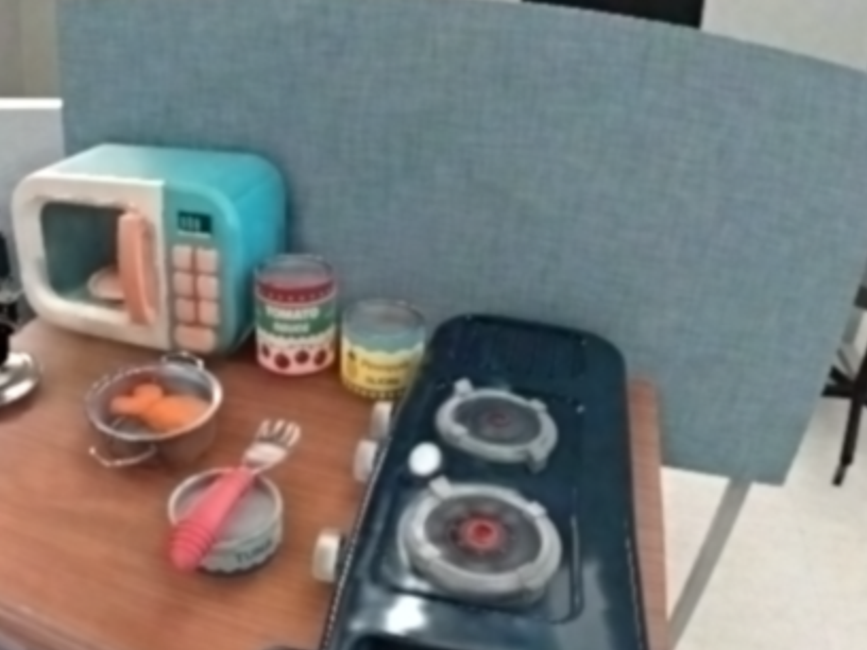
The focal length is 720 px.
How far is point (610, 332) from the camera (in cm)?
61.7
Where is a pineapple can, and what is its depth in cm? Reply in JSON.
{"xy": [398, 347], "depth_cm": 54.3}
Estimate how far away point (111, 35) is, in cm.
59.4
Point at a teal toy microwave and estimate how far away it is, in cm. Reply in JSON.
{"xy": [166, 277], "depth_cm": 56.4}
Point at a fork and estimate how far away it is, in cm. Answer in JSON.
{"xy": [198, 532], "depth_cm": 36.1}
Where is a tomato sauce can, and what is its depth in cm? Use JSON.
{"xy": [309, 296], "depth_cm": 55.0}
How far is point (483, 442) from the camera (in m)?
0.447
